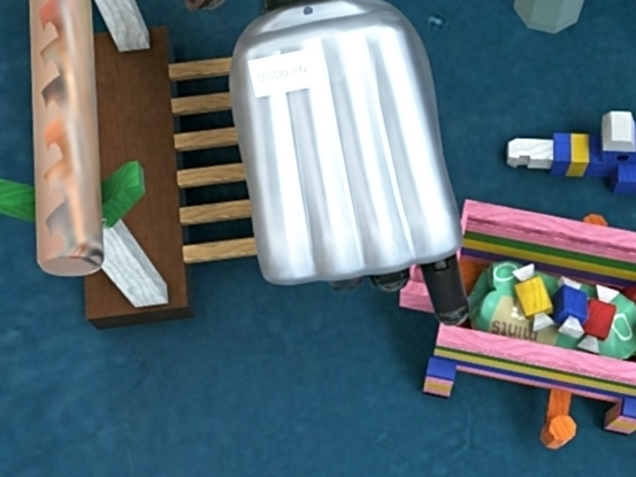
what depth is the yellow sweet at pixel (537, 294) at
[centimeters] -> 50.7 centimeters
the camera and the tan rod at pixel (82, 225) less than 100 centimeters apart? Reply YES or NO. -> YES
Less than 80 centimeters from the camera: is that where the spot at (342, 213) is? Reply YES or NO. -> YES
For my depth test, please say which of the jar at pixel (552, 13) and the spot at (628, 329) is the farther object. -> The jar at pixel (552, 13)
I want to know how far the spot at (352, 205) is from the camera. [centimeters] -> 36.1 centimeters
